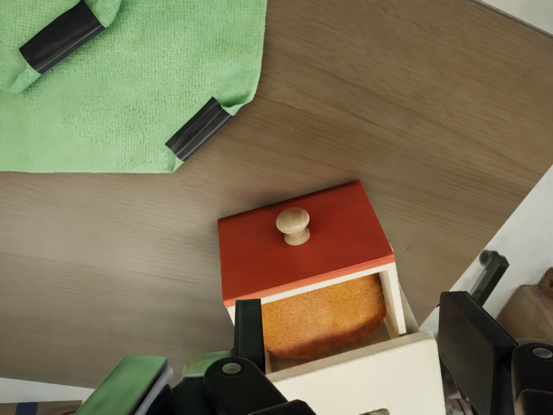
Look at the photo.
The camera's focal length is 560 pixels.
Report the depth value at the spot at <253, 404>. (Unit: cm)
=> 10.8 centimetres
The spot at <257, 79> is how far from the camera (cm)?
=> 36.0 centimetres
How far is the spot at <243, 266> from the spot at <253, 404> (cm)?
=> 27.7 centimetres
